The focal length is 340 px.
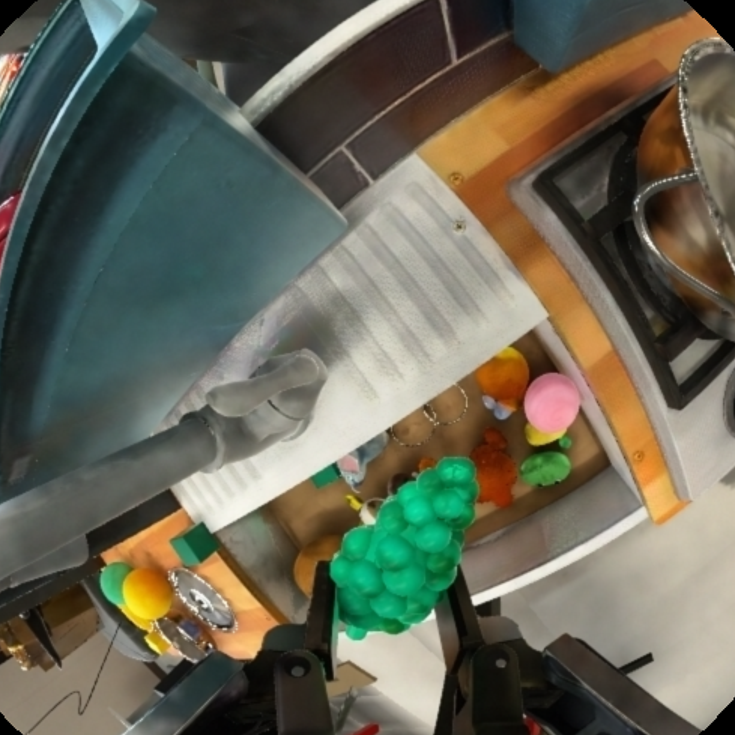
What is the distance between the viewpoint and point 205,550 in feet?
0.794

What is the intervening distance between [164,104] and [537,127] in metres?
0.193

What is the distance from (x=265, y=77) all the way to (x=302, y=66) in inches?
14.37

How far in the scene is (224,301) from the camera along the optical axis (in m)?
0.112

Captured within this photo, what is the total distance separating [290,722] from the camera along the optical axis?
42mm

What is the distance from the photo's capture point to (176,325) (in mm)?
99

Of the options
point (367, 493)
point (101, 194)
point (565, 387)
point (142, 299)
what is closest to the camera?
point (101, 194)

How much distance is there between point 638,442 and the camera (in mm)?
151

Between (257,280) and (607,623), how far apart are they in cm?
130.7

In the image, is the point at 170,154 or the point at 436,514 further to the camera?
the point at 436,514

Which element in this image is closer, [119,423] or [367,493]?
[119,423]

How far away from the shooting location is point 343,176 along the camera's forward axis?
0.149 metres

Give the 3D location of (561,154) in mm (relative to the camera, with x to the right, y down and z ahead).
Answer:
(99, -109, 130)

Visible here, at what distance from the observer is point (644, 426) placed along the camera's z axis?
0.149m

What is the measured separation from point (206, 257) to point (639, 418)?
0.216 m

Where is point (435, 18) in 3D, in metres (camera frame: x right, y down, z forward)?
(0.025, -0.126, 0.075)

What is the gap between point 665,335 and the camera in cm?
11.6
